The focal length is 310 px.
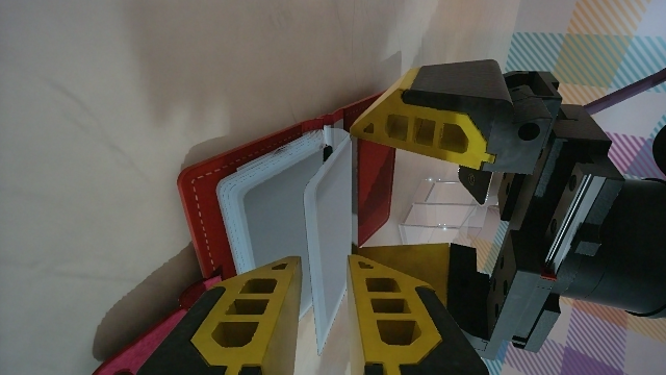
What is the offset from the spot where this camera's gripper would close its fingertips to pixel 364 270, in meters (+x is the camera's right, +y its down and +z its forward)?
(0.015, -0.003, -0.020)

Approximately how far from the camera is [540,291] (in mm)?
125

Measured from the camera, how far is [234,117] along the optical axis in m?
0.109

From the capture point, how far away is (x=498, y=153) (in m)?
0.104

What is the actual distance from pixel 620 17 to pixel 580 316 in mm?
543

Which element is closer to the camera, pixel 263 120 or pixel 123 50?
pixel 123 50

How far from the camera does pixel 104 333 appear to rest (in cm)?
9.3

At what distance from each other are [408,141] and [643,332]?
0.778m

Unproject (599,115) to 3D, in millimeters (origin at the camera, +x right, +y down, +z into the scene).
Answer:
(498, -135, 575)

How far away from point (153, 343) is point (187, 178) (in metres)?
0.054

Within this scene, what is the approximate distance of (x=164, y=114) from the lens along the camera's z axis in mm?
89

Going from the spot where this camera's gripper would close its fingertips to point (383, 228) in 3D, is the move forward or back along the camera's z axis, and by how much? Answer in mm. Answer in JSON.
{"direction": "forward", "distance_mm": 148}

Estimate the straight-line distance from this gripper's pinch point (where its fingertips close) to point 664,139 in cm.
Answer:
16.4

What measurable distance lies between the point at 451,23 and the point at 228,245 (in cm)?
25.9

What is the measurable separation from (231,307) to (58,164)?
0.056 metres

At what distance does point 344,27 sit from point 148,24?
9.1 cm

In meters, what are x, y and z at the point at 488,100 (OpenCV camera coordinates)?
(0.049, -0.028, 0.098)

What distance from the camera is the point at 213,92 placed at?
0.099 m

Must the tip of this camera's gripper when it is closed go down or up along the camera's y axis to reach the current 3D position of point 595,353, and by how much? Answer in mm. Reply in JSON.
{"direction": "down", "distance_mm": 277}

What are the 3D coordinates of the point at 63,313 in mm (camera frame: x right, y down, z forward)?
(-72, 34, 82)

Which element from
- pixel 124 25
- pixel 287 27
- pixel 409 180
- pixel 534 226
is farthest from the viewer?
pixel 409 180

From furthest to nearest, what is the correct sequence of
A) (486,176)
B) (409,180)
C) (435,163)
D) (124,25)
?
(435,163) > (409,180) > (486,176) > (124,25)

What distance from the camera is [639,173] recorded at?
0.604 m

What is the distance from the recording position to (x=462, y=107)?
0.104 metres

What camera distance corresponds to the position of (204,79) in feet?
0.314

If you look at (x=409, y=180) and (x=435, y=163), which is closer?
(x=409, y=180)

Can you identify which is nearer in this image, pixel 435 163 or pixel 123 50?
pixel 123 50
